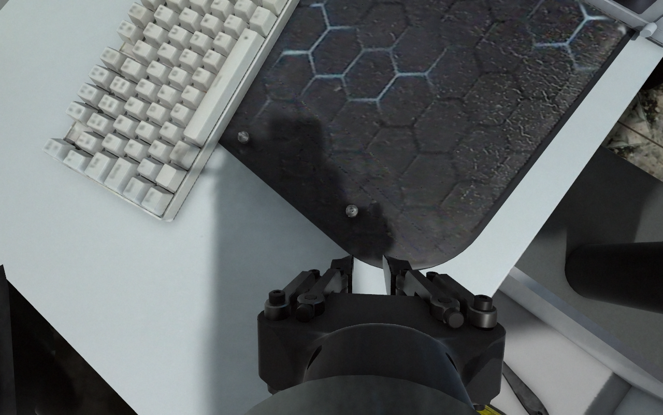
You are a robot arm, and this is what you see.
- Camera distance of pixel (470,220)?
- 28.3 centimetres
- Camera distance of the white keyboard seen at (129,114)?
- 30.2 centimetres
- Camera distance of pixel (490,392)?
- 11.6 centimetres
